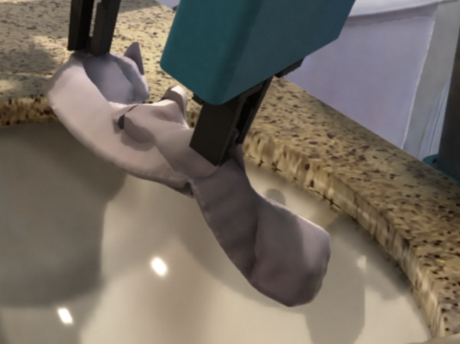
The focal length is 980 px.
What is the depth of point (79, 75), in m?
0.732
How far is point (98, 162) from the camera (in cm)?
85.6
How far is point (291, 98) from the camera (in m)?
0.855
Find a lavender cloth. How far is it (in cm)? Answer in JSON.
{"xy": [118, 92], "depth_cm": 75.6}
